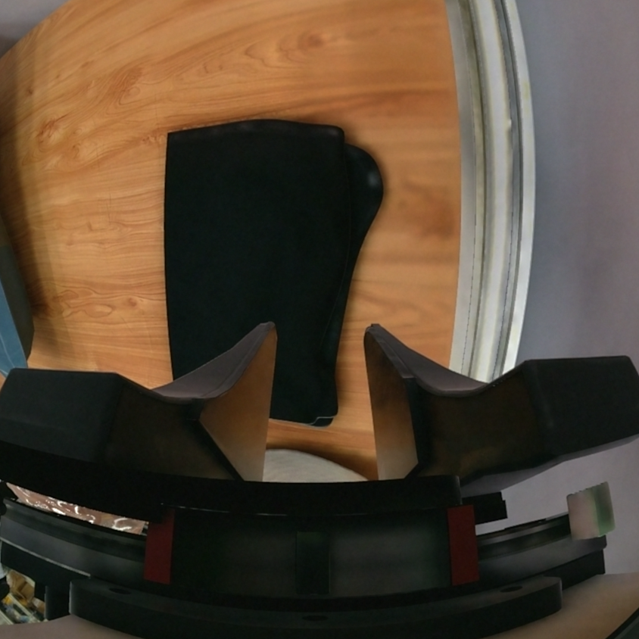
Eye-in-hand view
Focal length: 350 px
Input: What's the front-to-back distance from the point at 552,117 to the point at 42,300, relative to the camera (cm)? No need to be exact. Leave out the unit.
Output: 14
Input: How far away from the viewer does the point at 375,439 sit (cm)? No need to be exact. Leave out the unit.
Output: 13
Input: How far into the scene is the point at 383,341, counting from the camera (cm)? No need to be exact. Leave out the unit.
Output: 12
Input: What's the depth of the point at 47,404 in this frame (cm)? No need to be exact. Leave out the unit.
Output: 3
Input: What distance is the point at 149,182 from the camera at (cm)? No need to be exact. Leave out the unit.
Output: 23
Input: Find the distance between the point at 273,33 and the point at 42,300. (Unit: cm) No need to be exact. Leave out the unit.
Output: 36
